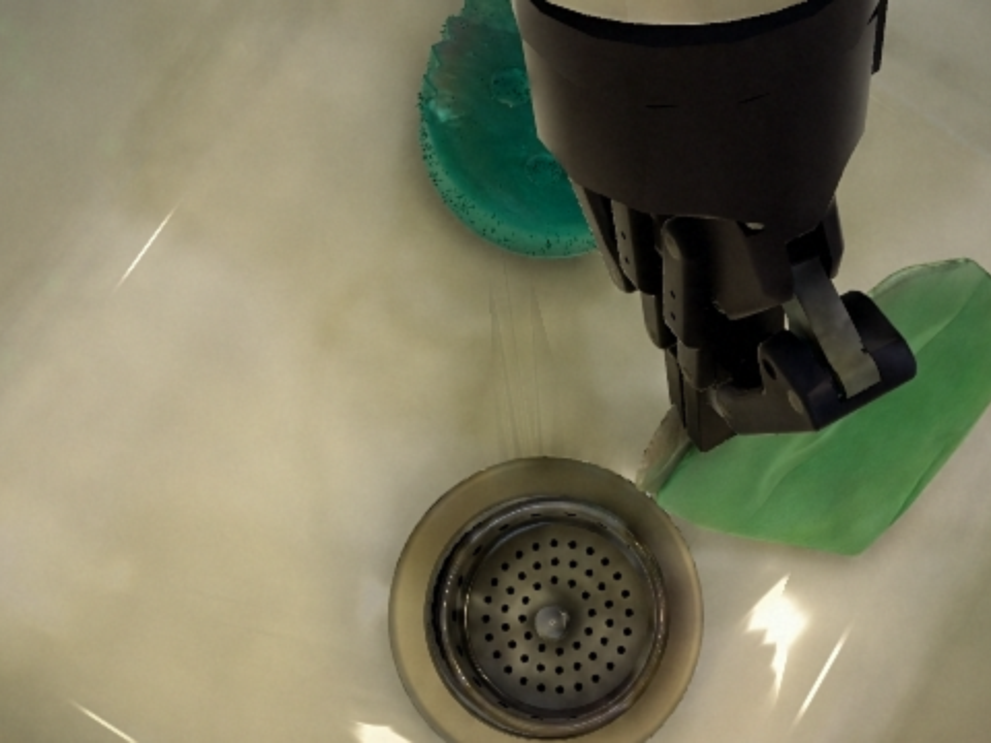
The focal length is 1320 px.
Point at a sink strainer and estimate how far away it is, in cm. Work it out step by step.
Position in the image: (581, 523)
Edges: (469, 532), (636, 699)
Size in pixels = √((636 - 469)² + (699 - 532)²) = 236 px
True size ≈ 8.5 cm
Depth = focal length · true size / size in pixels = 1320 · 8.5 / 236 = 47.5 cm
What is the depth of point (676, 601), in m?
0.48
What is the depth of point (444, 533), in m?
0.48
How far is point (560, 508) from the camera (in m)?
0.49
